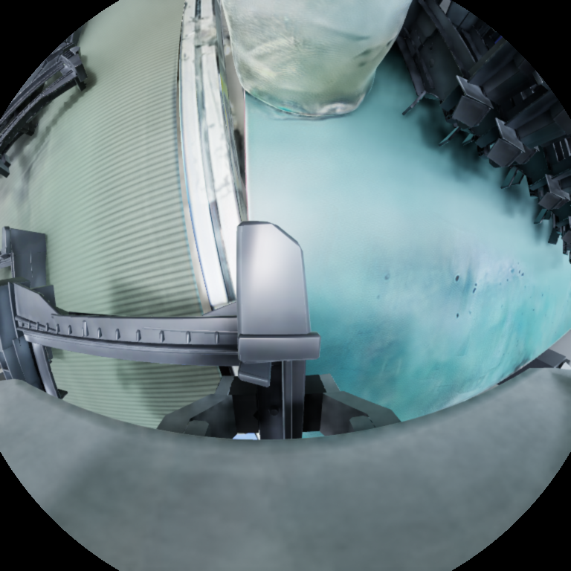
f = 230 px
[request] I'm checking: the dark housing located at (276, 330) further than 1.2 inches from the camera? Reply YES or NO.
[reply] YES
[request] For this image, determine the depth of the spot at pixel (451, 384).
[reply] Measured from the camera, the spot at pixel (451, 384) is 8.1 inches away.
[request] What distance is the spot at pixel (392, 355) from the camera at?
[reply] The estimated depth of the spot at pixel (392, 355) from the camera is 7.5 inches.
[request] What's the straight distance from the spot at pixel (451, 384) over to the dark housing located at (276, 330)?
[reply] Taking depth into account, the spot at pixel (451, 384) and the dark housing located at (276, 330) are 11.0 inches apart.
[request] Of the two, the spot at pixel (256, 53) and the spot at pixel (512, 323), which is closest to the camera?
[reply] The spot at pixel (256, 53) and the spot at pixel (512, 323) differ in depth, and the closer of them is the spot at pixel (256, 53).
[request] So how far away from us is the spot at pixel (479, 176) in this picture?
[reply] Looking through the camera, the spot at pixel (479, 176) is about 6.6 inches away.
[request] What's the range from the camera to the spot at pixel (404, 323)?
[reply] The camera sees the spot at pixel (404, 323) at a depth of 7.3 inches.
